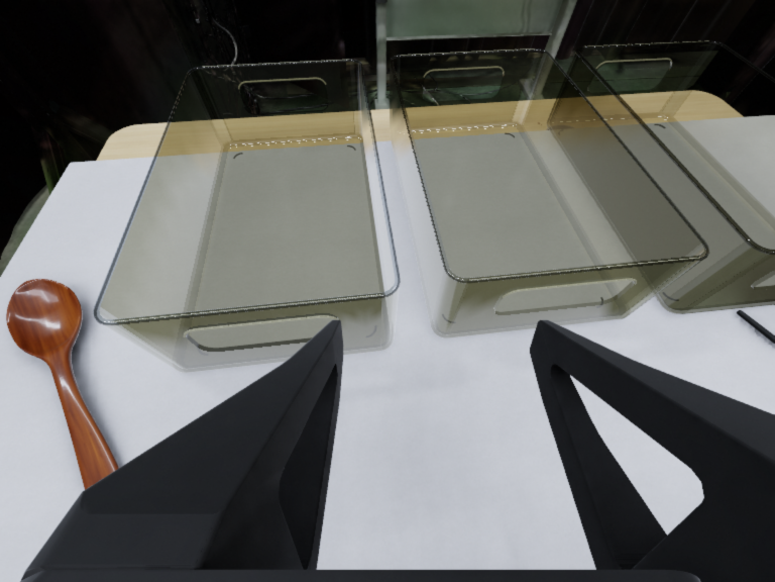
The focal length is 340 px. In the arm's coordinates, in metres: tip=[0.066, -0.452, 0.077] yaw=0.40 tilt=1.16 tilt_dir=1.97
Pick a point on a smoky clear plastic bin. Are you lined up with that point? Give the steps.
Smoky clear plastic bin: at (589, 240)
Where the gripper would land if lowered vertically: (412, 415)
Error right in the picture ≈ 0.153 m
Error up in the picture ≈ 0.139 m
Picture right, in the arm's axes = (cos(yaw), sin(yaw)) = (cos(0.40), sin(0.40)) = (0.921, 0.389)
Picture up, in the arm's axes = (-sin(yaw), cos(yaw)) = (-0.389, 0.921)
Move = error right · picture right + error up · picture up = 0.153 · (0.921, 0.389) + 0.139 · (-0.389, 0.921) = (0.087, 0.188) m
Target = tip + move = (0.066, -0.452) + (0.087, 0.188) = (0.153, -0.264) m
Length of the move = √(0.087² + 0.188²) = 0.207 m
Lined up (within 0.02 m)? 0.207 ≥ 0.02, so no
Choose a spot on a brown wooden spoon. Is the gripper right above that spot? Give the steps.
Brown wooden spoon: at (43, 311)
Where the gripper would land if lowered vertically: (412, 415)
Error right in the picture ≈ -0.265 m
Error up in the picture ≈ 0.069 m
Picture right, in the arm's axes = (cos(yaw), sin(yaw)) = (cos(0.40), sin(0.40)) = (0.921, 0.389)
Picture up, in the arm's axes = (-sin(yaw), cos(yaw)) = (-0.389, 0.921)
Move = error right · picture right + error up · picture up = -0.265 · (0.921, 0.389) + 0.069 · (-0.389, 0.921) = (-0.271, -0.040) m
Target = tip + move = (0.066, -0.452) + (-0.271, -0.040) = (-0.205, -0.492) m
Length of the move = √((-0.271)² + (-0.040)²) = 0.274 m
Lined up (within 0.02 m)? 0.274 ≥ 0.02, so no
